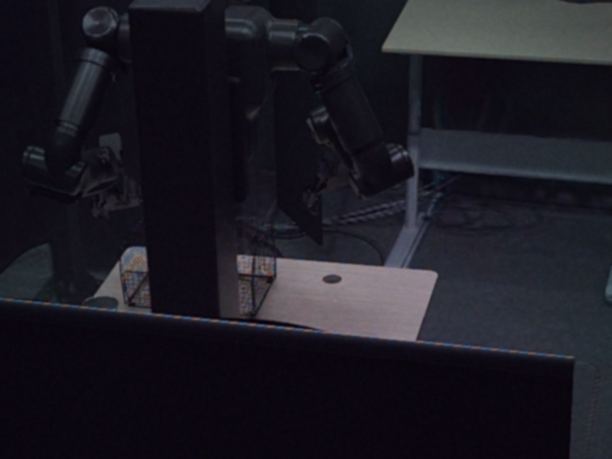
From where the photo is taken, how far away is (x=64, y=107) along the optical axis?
346.8cm

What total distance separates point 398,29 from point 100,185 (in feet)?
6.089

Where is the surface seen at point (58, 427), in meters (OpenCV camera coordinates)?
(-0.312, 0.250, 2.151)

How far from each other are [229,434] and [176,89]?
4.187ft

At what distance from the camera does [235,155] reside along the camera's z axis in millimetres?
3460

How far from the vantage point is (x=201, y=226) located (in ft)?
11.061

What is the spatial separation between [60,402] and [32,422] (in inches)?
2.14

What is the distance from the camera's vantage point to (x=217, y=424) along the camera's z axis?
2.089 m

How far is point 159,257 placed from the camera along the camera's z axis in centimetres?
342.7

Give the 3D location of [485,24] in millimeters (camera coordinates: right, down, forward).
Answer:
(571, -653, 5432)

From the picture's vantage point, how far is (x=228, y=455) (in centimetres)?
210.8

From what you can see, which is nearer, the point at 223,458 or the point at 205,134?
the point at 223,458

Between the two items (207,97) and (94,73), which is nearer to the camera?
(207,97)

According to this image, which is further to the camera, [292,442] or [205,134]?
[205,134]

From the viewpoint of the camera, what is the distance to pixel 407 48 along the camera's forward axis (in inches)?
207.06

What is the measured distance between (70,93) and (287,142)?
2.208 m

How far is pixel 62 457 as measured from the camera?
217.0 centimetres

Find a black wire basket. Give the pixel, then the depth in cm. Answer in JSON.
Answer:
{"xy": [249, 315], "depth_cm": 402.5}
